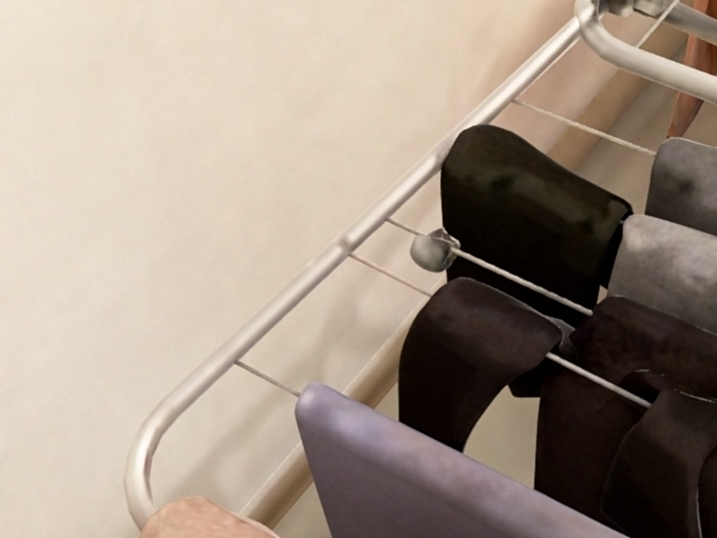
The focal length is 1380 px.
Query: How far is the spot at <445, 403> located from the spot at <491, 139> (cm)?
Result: 14.9 cm
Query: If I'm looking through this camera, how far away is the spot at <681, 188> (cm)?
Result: 75.8 cm
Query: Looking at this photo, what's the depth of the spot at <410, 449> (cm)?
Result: 63.4 cm
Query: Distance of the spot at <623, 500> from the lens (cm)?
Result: 68.3 cm
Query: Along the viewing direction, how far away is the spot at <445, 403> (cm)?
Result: 72.9 cm
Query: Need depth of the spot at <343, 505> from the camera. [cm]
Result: 70.5 cm
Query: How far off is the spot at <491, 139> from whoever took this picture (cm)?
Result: 76.3 cm
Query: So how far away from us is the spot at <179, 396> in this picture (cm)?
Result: 66.7 cm
